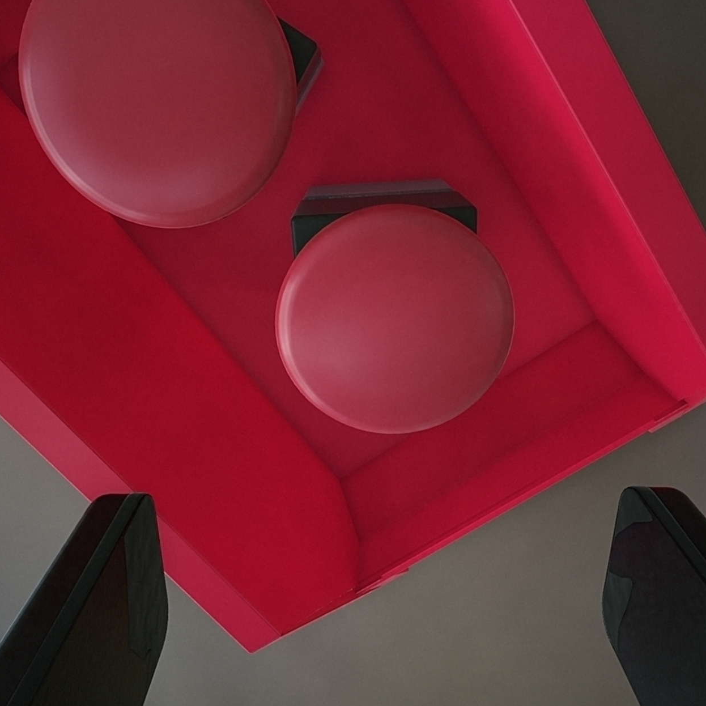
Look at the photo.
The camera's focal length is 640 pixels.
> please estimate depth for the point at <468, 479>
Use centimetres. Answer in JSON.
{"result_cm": 17.6}
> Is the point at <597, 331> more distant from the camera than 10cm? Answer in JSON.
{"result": true}
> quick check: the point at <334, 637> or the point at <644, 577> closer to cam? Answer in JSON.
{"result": "point at <644, 577>"}
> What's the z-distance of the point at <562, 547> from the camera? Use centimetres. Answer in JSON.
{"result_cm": 21.3}
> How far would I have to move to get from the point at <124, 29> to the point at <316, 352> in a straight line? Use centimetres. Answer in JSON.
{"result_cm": 5.4}
